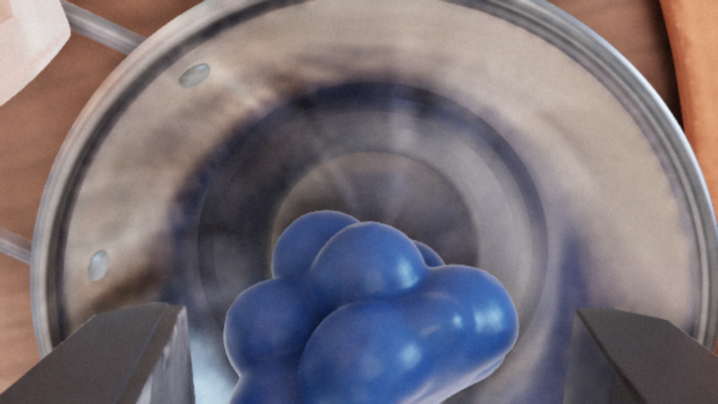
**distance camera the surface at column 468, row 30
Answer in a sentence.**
The z-distance from the camera to the surface at column 468, row 30 is 10.2 centimeters.

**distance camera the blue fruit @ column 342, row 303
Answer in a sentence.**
The z-distance from the camera to the blue fruit @ column 342, row 303 is 10.2 centimeters.

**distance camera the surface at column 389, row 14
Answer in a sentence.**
The z-distance from the camera to the surface at column 389, row 14 is 10.1 centimeters.

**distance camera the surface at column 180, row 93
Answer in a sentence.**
The z-distance from the camera to the surface at column 180, row 93 is 10.5 centimeters.

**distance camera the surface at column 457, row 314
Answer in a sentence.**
The z-distance from the camera to the surface at column 457, row 314 is 9.5 centimeters.

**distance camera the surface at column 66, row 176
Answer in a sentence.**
The z-distance from the camera to the surface at column 66, row 176 is 9.7 centimeters.

